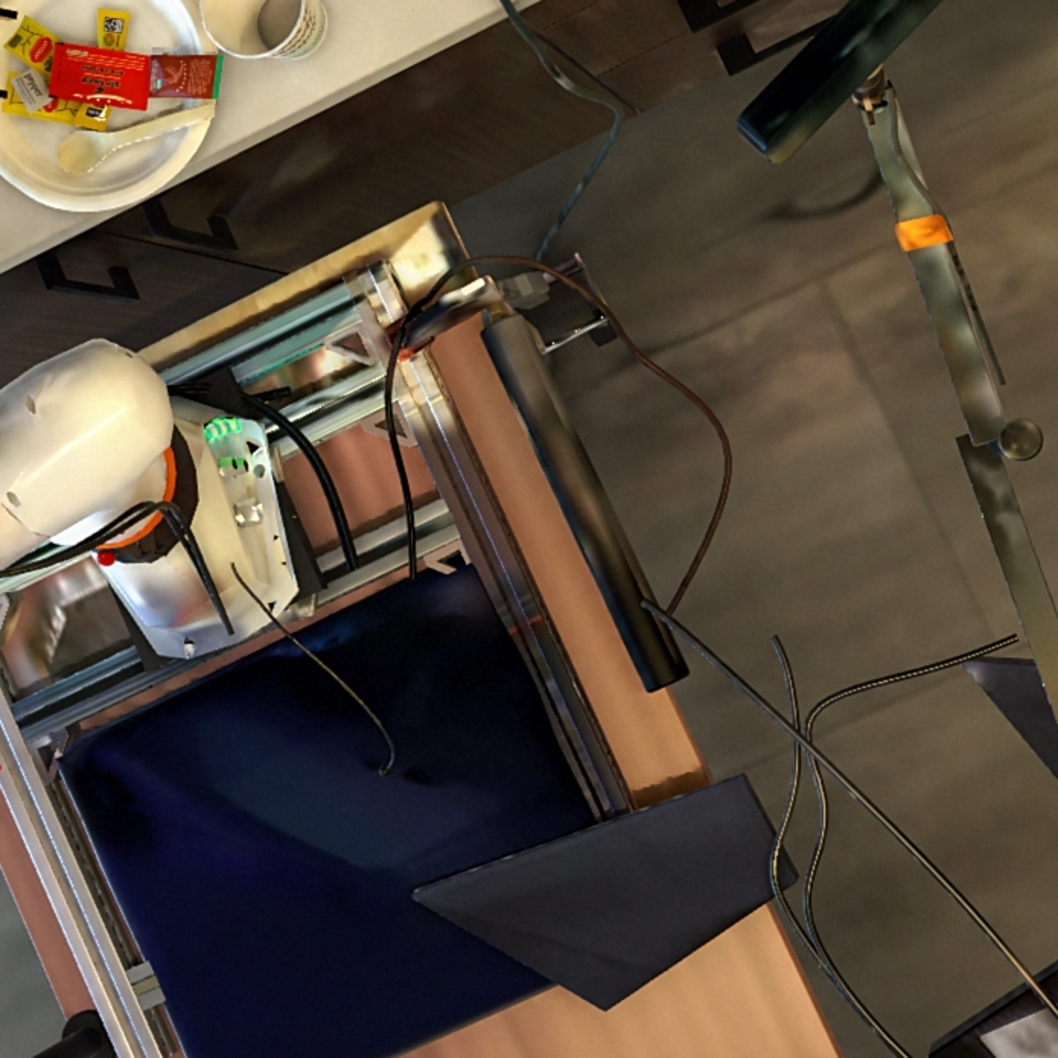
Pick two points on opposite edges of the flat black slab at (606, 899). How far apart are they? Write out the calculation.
True size ≈ 13.3 cm
Endpoints: (581, 829), (638, 989)
Size in the image = √((638 − 581)² + (989 − 829)²) = 170 px
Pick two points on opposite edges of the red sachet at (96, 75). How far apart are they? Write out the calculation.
True size ≈ 8.2 cm
Endpoints: (51, 69), (149, 83)
Size in the image = √((149 − 51)² + (83 − 69)²) = 99 px
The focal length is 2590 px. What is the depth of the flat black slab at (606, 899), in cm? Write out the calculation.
Depth = focal length × true size ÷ size in the image = 2590 × 13.3 ÷ 170 = 202.6 cm
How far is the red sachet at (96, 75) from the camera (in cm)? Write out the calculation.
Depth = focal length × true size ÷ size in the image = 2590 × 8.2 ÷ 99 = 214.5 cm
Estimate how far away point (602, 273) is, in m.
2.966
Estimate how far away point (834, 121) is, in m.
2.915
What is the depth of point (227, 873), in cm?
215.0
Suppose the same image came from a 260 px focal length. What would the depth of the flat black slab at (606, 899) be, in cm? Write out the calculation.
Depth = focal length × true size ÷ size in the image = 260 × 13.3 ÷ 170 = 20.3 cm
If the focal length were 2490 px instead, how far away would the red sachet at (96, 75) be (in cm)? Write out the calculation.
Depth = focal length × true size ÷ size in the image = 2490 × 8.2 ÷ 99 = 206.2 cm
